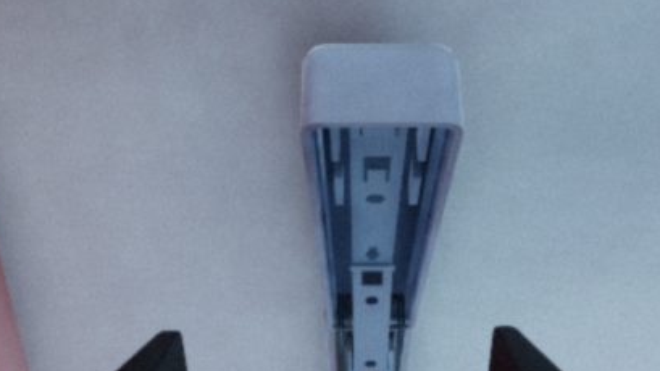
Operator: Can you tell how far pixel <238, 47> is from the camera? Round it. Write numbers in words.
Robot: Fifteen centimetres.
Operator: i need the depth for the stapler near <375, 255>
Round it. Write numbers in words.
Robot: Seventeen centimetres.
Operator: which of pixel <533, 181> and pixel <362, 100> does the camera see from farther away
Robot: Pixel <533, 181>.
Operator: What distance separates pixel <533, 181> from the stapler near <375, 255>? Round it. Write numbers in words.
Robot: Four centimetres.
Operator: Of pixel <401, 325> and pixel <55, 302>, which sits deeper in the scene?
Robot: Pixel <55, 302>.
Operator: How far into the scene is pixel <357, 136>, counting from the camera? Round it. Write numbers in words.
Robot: Twelve centimetres.
